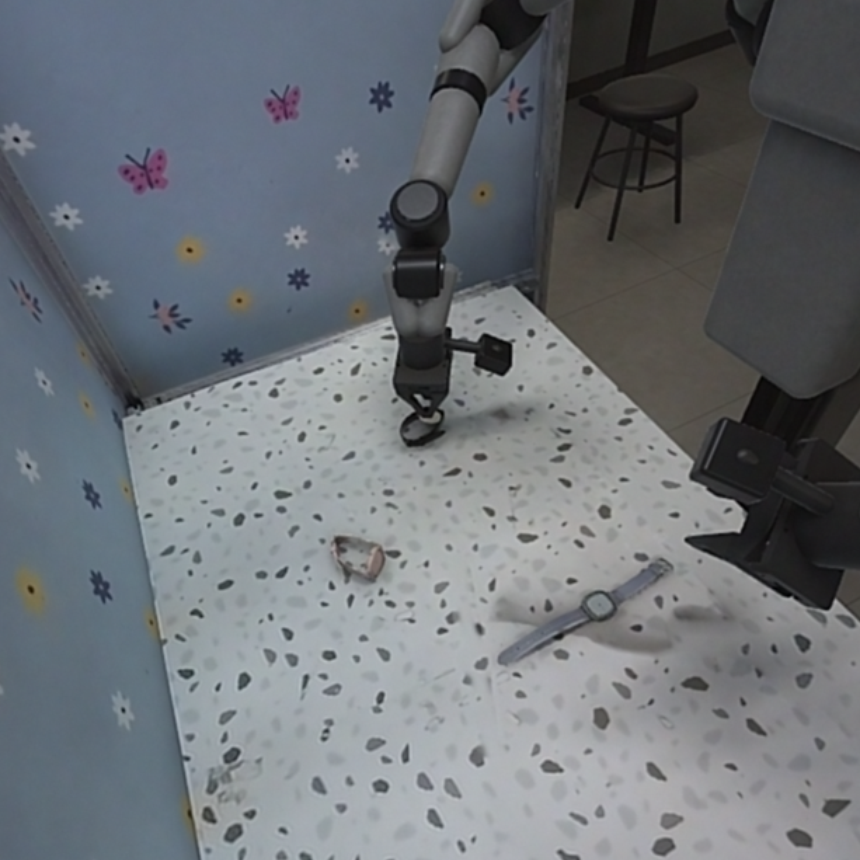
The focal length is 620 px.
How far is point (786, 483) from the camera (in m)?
0.385
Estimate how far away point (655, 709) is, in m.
0.602
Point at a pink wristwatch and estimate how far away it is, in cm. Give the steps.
Location: (372, 564)
Opposite edges: (331, 547), (383, 565)
Apparent size = √((383 − 331)² + (565 − 547)²) = 55 px
Real size ≈ 6.6 cm
Depth = focal length × real size ÷ apparent size = 620 × 6.6 ÷ 55 = 74.4 cm
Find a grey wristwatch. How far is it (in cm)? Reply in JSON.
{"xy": [599, 608], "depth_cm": 66.7}
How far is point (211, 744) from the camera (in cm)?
63.6
